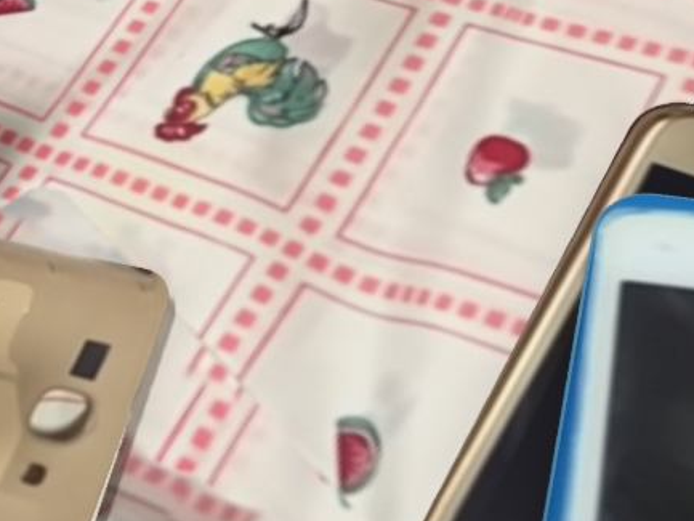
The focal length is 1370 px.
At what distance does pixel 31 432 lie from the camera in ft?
1.027

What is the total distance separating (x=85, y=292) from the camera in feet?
1.092

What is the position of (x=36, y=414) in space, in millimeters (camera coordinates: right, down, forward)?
(-73, 36, 315)

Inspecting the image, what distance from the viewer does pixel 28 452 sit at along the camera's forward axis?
31.0cm

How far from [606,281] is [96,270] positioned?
0.435ft

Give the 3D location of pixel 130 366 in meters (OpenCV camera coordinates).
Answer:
(-0.051, 0.025, 0.319)

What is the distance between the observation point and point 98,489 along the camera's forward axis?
0.301 meters

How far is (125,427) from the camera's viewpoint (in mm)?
305

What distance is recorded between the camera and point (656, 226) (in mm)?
263

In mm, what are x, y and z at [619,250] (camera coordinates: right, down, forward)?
(50, -2, 261)

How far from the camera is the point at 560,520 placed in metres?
0.234

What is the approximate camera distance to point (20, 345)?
327 millimetres

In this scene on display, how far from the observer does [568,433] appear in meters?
0.242
